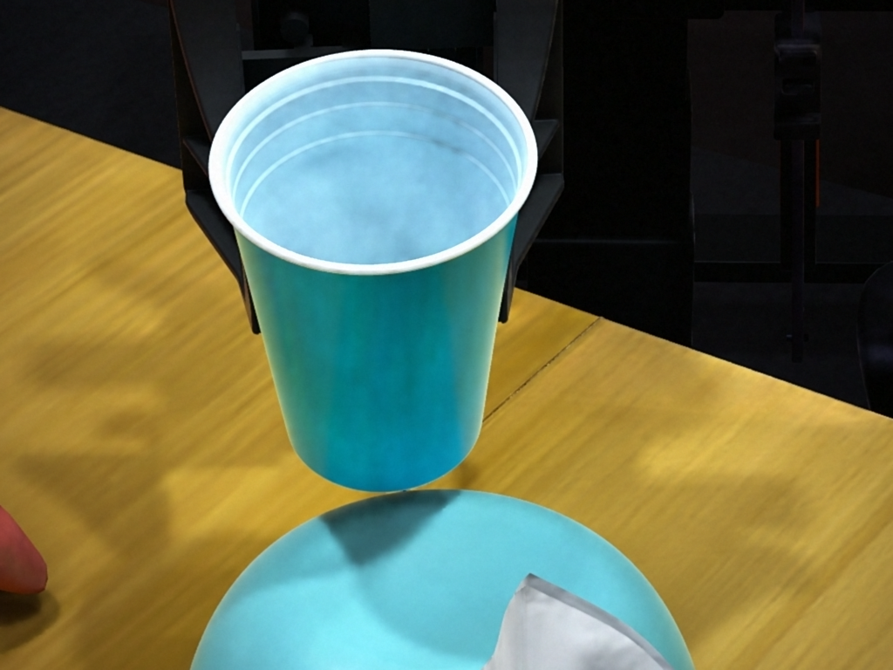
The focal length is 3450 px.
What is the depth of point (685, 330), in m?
1.659
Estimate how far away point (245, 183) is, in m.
1.038
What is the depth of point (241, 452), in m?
1.239
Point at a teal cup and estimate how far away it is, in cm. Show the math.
Location: (362, 329)
Endpoints: (339, 53), (464, 458)
Apparent size = √((464 - 339)² + (458 - 53)²) = 424 px
Actual size ≈ 13.3 cm
Depth = focal length × actual size / apparent size = 3450 × 13.3 / 424 = 108.2 cm
